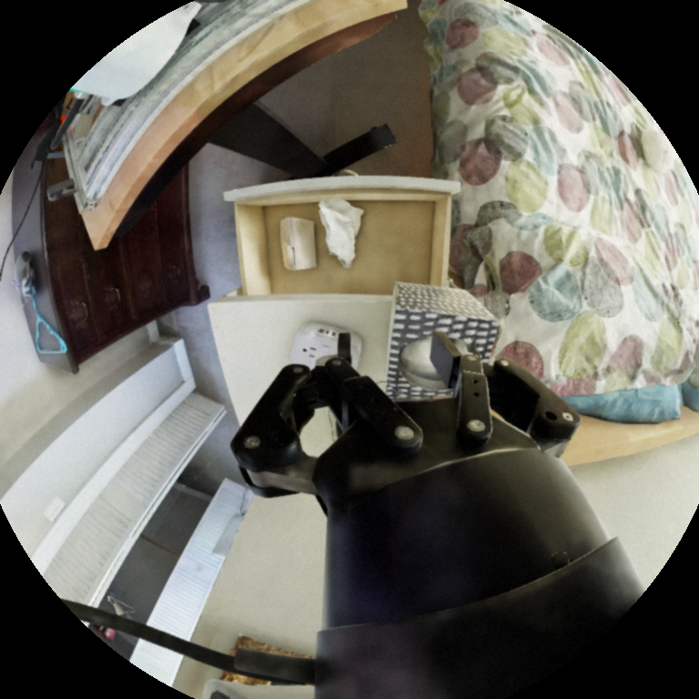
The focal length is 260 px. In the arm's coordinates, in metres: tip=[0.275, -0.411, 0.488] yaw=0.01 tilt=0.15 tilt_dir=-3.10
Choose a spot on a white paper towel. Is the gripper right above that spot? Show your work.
White paper towel: pixel (339, 240)
Going straight down, the gripper lands at: (386, 262)
Error right in the image ≈ -0.091 m
Error up in the image ≈ 0.050 m
Image right, in the arm's axes = (cos(yaw), sin(yaw)) = (cos(0.01), sin(0.01)) = (1.000, 0.010)
Image up, in the arm's axes = (-sin(yaw), cos(yaw)) = (-0.010, 1.000)
Move = error right · image right + error up · image up = -0.091 · (1.000, 0.010) + 0.050 · (-0.010, 1.000) = (-0.091, 0.049) m
Target = tip + move = (0.275, -0.411) + (-0.091, 0.049) = (0.184, -0.362) m
Length of the move = √((-0.091)² + 0.049²) = 0.103 m
Lined up (within 0.02 m)? 0.103 ≥ 0.02, so no
